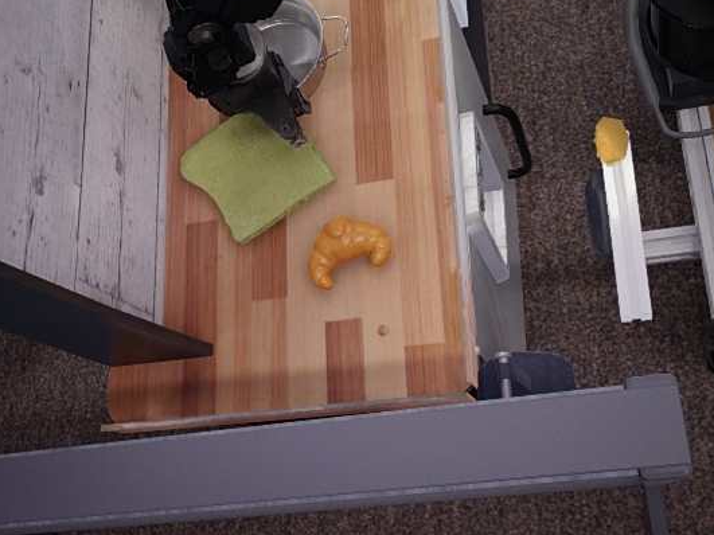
Please compare the orange croissant at (x=343, y=248) and the spot at pixel (x=464, y=436) and say which is nearer to the camera.
Answer:
the spot at pixel (x=464, y=436)
Can you tell how far the spot at pixel (x=519, y=321) is from the camera? I need it in centimeters.
Answer:
108.4 cm
I'm checking: the spot at pixel (x=50, y=394) further than 60 cm from the camera?
Answer:
yes
What is the Euclidean distance between the spot at pixel (x=199, y=36) and the orange croissant at (x=343, y=248)? I need it in centimeters.
Answer:
21.2 cm
Estimate the distance between the camera and the spot at pixel (x=558, y=195). I need it in centimeters.
Answer:
119.9 cm
Range to the spot at pixel (x=199, y=36)? I need it in centimeters.
Answer:
50.4 cm
